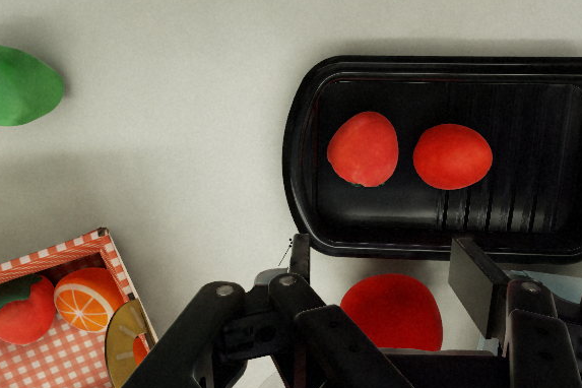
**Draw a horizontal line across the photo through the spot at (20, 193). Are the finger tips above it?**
no

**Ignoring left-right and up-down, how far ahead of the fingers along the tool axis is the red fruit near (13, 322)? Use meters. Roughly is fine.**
about 0.08 meters

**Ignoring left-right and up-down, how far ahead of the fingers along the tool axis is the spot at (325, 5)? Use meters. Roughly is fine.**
about 0.17 meters

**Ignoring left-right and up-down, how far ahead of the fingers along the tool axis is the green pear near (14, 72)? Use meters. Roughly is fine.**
about 0.11 meters

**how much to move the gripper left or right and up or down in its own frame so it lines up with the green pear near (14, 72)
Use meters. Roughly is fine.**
0.23 meters left; 0.08 meters up

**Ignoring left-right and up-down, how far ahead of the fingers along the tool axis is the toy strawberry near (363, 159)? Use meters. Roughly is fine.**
about 0.11 meters

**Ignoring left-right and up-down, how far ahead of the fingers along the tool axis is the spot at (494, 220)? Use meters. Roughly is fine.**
about 0.15 meters

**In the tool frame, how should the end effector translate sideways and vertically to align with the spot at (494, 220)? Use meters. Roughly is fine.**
0.12 meters right; 0.04 meters down

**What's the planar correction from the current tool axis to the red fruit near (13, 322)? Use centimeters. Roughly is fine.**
24 centimeters left; 10 centimeters down

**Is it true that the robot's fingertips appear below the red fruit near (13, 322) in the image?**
no

